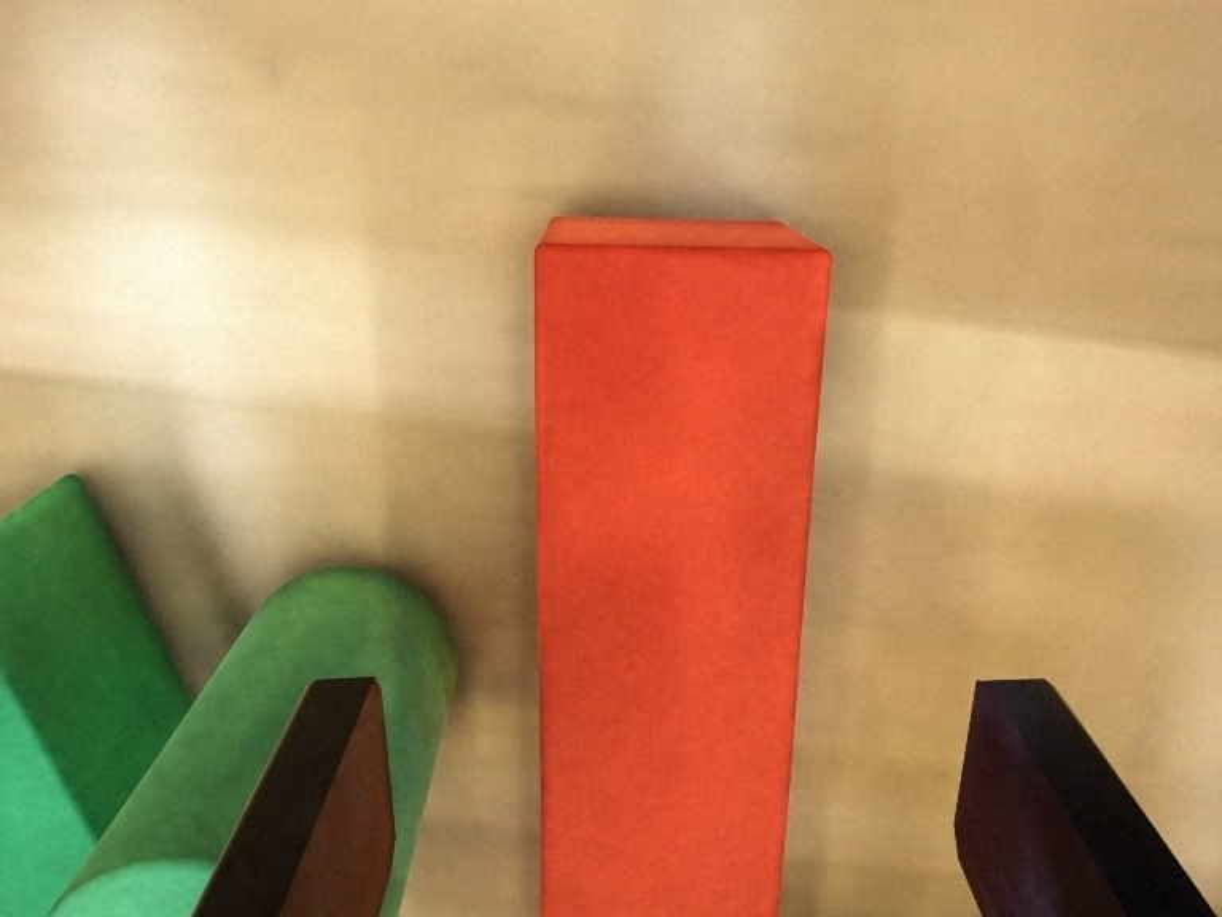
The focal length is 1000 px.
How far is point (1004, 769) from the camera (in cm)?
8.6
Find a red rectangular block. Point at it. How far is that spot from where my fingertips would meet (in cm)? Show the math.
Where the fingertips would meet: at (674, 737), depth ~ 10.0 cm
Red rectangular block: at (719, 378), depth ~ 12.5 cm
Ahead = object depth - fingertip depth = 12.5 - 10.0 = 2.5 cm
Right of the fingertips ~ 0.7 cm
Down from the fingertips ~ -3.8 cm
Straight-line distance = sqrt(ahead**2 + right**2 + down**2) = sqrt(2.5**2 + 0.7**2 + (-3.8)**2) = 4.6 cm
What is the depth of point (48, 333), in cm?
16.0
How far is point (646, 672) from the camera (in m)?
0.138
